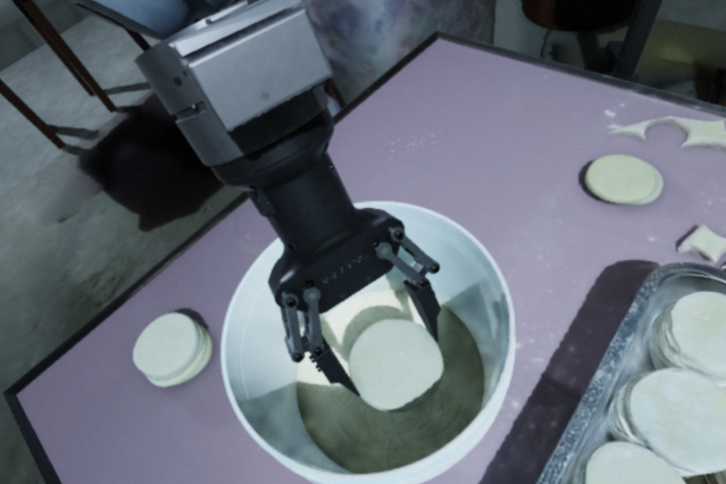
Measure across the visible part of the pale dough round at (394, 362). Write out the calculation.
Real span ≈ 7.4 cm
Edge pixels: (372, 323), (419, 406)
Span in the image = √((419 - 372)² + (406 - 323)²) = 95 px
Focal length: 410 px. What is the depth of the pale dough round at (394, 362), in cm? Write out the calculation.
Depth = focal length · real span / span in the image = 410 · 7.4 / 95 = 31.9 cm
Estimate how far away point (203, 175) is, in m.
1.83
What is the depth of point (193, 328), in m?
0.45
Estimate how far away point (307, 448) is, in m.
0.32
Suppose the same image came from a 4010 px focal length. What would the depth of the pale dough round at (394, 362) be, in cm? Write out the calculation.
Depth = focal length · real span / span in the image = 4010 · 7.4 / 95 = 312.4 cm
